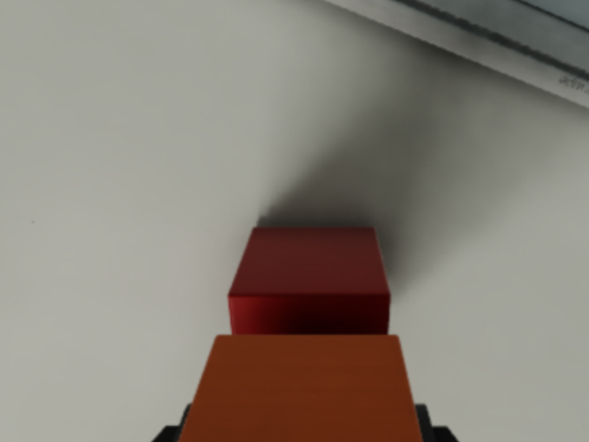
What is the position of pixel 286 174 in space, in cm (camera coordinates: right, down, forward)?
(-0.3, -1.8, 17.3)

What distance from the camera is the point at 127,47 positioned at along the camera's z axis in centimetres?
15.8

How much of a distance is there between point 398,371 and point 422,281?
8.8cm

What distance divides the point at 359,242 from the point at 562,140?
0.281 ft

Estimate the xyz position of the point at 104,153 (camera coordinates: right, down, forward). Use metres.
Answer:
(-0.072, -0.026, 0.175)

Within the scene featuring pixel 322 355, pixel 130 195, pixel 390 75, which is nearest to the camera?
pixel 322 355

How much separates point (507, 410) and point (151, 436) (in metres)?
0.180

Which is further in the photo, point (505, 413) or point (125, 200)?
point (505, 413)

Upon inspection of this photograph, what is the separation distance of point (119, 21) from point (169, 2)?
19 millimetres

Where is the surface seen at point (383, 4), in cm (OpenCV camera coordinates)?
(2.7, -6.6, 13.2)

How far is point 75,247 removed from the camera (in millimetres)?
193

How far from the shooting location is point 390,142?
0.540 ft

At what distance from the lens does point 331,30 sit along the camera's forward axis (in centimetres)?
15.1

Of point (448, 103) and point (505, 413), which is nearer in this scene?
point (448, 103)

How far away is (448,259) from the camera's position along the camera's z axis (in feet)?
0.599

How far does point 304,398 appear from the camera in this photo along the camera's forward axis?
0.329 feet

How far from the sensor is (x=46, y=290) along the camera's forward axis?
0.664ft

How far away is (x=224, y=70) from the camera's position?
0.521 feet

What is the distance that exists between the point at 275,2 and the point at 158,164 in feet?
0.242

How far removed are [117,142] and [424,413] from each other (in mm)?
141

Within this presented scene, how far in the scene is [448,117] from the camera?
0.159 metres

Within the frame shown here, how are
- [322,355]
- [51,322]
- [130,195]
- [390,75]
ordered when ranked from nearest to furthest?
[322,355] < [390,75] < [130,195] < [51,322]
